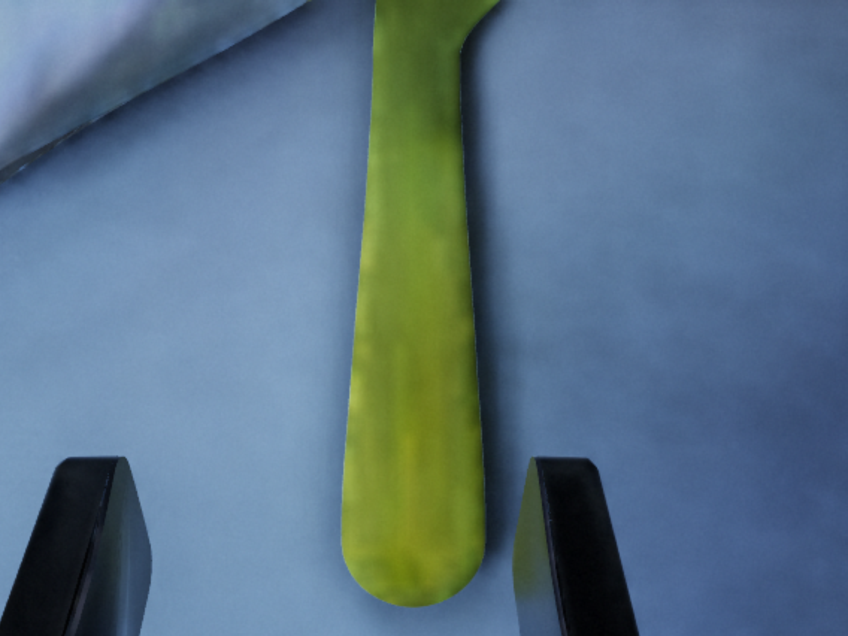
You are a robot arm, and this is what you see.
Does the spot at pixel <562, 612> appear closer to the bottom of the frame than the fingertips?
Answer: Yes.
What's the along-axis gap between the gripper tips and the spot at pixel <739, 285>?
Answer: 0.049 m.
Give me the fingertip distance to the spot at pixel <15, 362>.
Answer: Around 0.072 m, I'd say.
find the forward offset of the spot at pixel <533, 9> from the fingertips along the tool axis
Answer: 0.072 m more.
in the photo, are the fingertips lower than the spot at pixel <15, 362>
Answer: Yes.
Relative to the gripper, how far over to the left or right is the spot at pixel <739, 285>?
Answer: It comes to 0.065 m to the right.
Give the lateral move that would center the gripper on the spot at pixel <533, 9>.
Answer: Roughly 0.030 m to the right.
